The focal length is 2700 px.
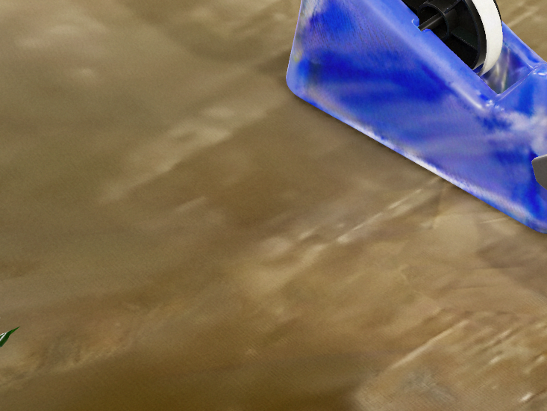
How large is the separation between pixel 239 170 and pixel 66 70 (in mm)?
137

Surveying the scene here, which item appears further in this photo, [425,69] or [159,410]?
[425,69]

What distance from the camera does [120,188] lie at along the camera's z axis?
5.153 ft

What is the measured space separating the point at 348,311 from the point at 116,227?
0.146 metres

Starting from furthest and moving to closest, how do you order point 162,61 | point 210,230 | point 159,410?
point 162,61 > point 210,230 > point 159,410

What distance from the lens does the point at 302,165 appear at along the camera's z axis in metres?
1.590

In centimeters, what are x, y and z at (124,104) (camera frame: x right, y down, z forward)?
(-8.9, -6.1, 162.6)

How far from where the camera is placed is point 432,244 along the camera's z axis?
1.543 meters

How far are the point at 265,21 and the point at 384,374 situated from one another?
1.013 feet

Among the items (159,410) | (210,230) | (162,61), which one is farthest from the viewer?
(162,61)

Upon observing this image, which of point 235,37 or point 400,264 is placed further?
point 235,37

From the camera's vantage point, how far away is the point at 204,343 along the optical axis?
4.859 ft

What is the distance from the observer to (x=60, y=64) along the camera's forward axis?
1.651 m

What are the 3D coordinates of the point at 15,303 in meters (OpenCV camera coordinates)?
(-0.143, 0.054, 1.500)

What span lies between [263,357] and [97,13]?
31.3cm

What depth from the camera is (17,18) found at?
1682 mm

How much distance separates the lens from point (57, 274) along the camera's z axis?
1.517 meters

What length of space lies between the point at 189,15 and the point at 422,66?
0.201 m

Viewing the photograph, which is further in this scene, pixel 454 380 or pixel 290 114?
pixel 290 114

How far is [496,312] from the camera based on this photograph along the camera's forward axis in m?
1.504

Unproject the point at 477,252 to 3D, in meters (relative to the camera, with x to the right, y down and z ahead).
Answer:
(0.117, 0.027, 1.539)

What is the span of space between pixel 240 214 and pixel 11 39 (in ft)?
0.686

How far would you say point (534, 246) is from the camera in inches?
60.81
